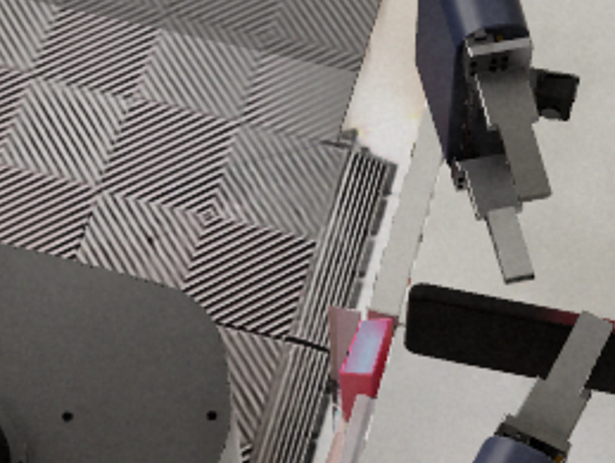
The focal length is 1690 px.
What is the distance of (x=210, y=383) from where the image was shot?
1.93m

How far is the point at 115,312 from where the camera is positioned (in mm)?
1976

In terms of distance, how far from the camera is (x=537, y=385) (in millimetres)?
885

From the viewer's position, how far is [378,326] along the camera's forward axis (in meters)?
1.20

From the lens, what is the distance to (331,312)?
3.999 ft

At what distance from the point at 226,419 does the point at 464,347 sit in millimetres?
971

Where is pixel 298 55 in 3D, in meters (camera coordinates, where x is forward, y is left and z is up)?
(2.645, 0.015, 0.275)

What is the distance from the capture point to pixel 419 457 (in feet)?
3.79

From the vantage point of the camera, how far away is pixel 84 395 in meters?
1.93

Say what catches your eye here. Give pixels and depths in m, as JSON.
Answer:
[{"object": "black smartphone", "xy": [471, 335], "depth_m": 0.949}]

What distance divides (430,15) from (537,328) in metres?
0.22

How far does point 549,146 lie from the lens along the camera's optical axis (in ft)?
4.17

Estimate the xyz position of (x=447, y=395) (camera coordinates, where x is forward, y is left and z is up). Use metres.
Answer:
(1.175, -0.098, -0.114)
